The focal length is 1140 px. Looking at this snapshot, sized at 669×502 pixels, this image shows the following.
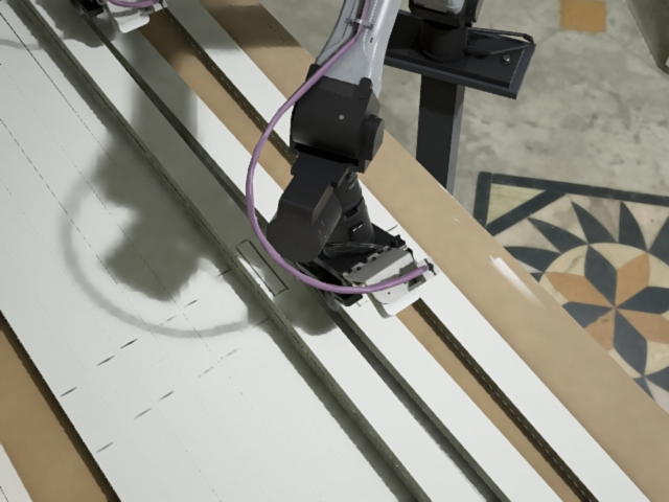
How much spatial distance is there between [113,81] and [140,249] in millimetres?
244

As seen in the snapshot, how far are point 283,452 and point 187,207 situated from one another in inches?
13.23

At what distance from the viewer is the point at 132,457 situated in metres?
1.205

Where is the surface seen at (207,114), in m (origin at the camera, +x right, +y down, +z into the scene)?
(-0.160, -0.172, 1.443)

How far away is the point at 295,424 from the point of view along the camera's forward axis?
1.224 m

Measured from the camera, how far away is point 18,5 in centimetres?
159.5

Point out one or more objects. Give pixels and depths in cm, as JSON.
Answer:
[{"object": "white slat", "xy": [141, 358], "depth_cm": 127.3}]

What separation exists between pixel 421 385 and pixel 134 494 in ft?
1.053

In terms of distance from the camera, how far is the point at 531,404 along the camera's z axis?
1232 millimetres

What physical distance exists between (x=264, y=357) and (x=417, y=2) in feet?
1.580

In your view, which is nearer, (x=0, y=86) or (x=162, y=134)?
(x=162, y=134)

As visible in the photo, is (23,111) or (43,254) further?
(23,111)

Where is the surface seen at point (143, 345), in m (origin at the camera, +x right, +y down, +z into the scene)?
(-0.214, 0.106, 1.282)

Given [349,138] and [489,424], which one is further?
[489,424]

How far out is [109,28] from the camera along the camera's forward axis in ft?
5.024

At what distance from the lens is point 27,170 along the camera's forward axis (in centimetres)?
142.7

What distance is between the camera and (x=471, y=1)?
56.26 inches

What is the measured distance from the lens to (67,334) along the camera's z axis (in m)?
1.292
